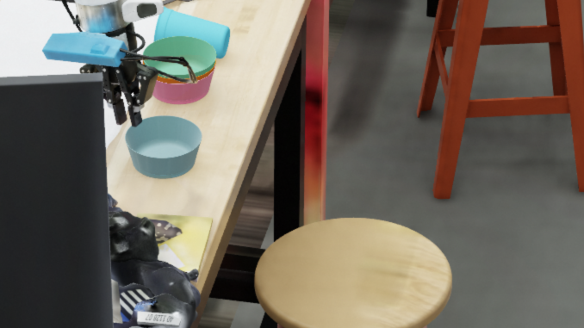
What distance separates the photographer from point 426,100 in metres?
6.342

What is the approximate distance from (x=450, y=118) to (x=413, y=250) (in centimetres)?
121.1

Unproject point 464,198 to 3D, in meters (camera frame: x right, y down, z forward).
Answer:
(0.374, 0.075, 6.085)

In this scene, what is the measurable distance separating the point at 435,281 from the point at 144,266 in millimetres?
775

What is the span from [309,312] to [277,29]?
0.487m

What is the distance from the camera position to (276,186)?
5.119 meters

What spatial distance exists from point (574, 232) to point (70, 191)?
302.7 cm

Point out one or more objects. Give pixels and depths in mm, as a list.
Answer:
- pink bowl [165,92]: 4550 mm
- blue bowl [157,136]: 4461 mm

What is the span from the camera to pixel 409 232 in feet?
15.936

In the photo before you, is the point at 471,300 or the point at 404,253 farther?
the point at 471,300

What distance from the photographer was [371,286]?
15.518ft

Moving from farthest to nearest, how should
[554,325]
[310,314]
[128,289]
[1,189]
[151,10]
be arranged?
[554,325], [310,314], [151,10], [128,289], [1,189]

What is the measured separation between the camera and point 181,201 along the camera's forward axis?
14.242 ft

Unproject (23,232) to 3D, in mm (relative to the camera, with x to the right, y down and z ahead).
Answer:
(-295, 75, 3101)

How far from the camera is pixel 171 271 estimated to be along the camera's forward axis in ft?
13.418

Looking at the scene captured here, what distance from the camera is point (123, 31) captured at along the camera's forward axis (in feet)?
14.178

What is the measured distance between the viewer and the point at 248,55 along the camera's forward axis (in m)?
4.696

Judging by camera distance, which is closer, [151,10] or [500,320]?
[151,10]
